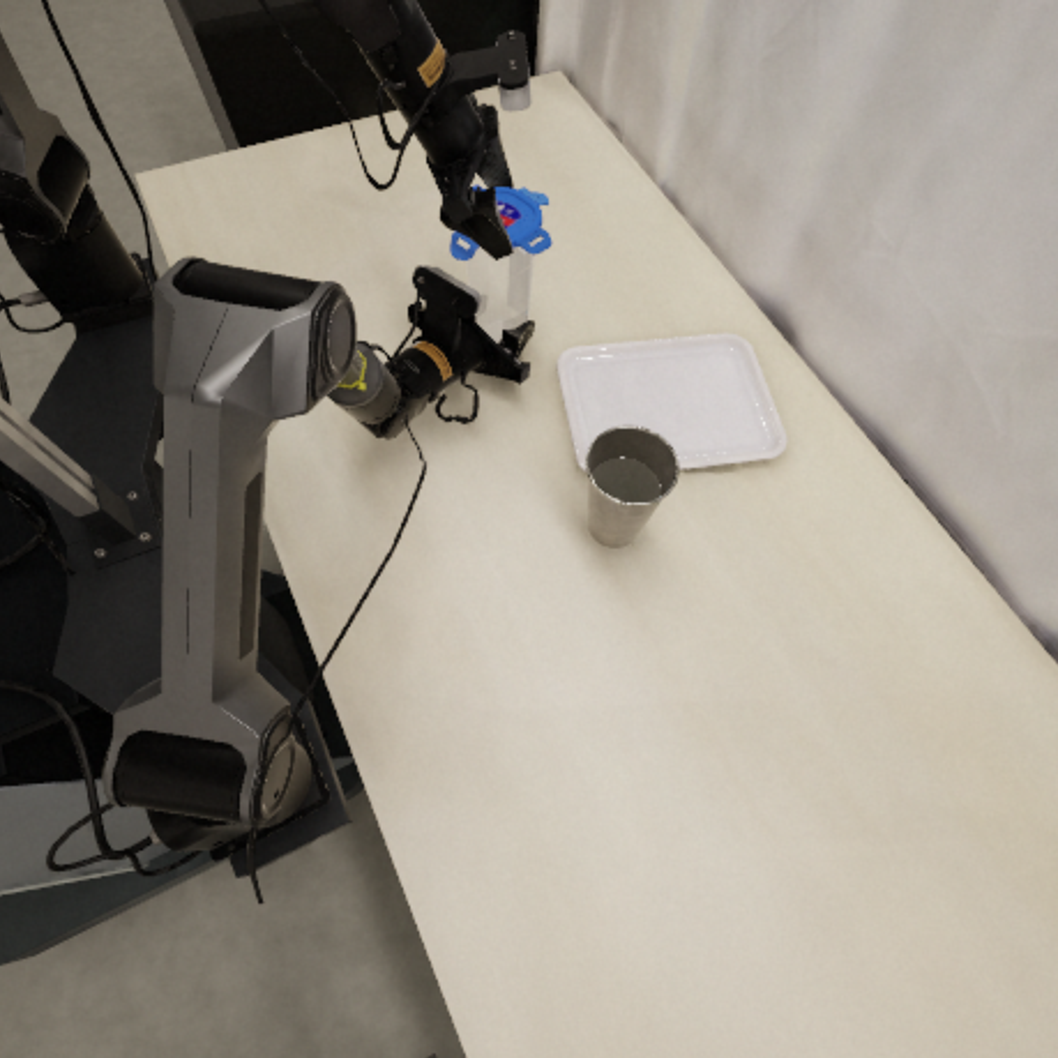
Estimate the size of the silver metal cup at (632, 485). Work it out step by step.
Real size ≈ 12.1 cm
Edges: (632, 427), (632, 541)
Size in the image = 541 - 427 = 114 px
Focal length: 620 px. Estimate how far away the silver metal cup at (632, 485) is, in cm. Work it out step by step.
Depth = focal length × real size / size in the image = 620 × 12.1 / 114 = 65.8 cm
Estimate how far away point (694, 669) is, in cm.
62.9
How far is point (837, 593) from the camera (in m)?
0.674
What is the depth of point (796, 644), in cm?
64.7
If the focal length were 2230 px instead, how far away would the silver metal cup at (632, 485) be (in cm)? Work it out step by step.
Depth = focal length × real size / size in the image = 2230 × 12.1 / 114 = 236.7 cm
